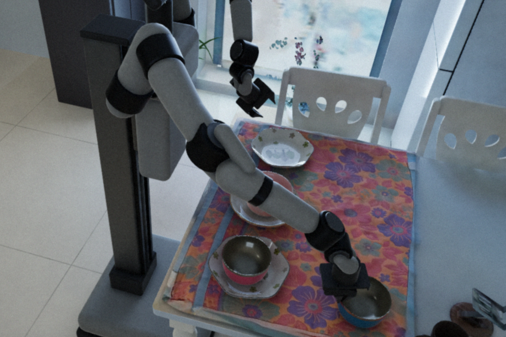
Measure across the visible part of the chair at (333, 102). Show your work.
Physical size ~ 37.5 cm
Opposite edges: (279, 92), (385, 112)
Size in pixels = sqrt((385 - 279)**2 + (112 - 92)**2) = 108 px
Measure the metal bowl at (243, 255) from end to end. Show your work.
Physical size ~ 12.7 cm
Opposite edges: (246, 235), (246, 285)
Size in pixels = 285 - 235 = 50 px
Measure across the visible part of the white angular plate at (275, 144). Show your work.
Physical size ~ 20.2 cm
Opposite edges: (251, 148), (313, 148)
Size in pixels = 313 - 251 = 62 px
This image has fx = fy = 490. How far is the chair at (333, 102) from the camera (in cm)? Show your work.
Distance from the camera = focal length * physical size / size in pixels = 490 * 37.5 / 108 = 170.1 cm
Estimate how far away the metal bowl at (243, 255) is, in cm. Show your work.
Distance from the camera = focal length * physical size / size in pixels = 490 * 12.7 / 50 = 124.5 cm
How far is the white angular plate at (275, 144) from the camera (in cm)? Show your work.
Distance from the camera = focal length * physical size / size in pixels = 490 * 20.2 / 62 = 159.6 cm
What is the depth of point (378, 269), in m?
1.27
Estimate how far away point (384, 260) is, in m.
1.29
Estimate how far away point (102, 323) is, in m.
1.73
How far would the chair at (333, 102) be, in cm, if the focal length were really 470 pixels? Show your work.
Distance from the camera = focal length * physical size / size in pixels = 470 * 37.5 / 108 = 163.2 cm
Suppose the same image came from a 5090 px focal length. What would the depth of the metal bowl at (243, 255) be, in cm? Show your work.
Distance from the camera = focal length * physical size / size in pixels = 5090 * 12.7 / 50 = 1292.9 cm
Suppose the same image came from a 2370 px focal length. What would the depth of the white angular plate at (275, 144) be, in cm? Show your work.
Distance from the camera = focal length * physical size / size in pixels = 2370 * 20.2 / 62 = 772.2 cm
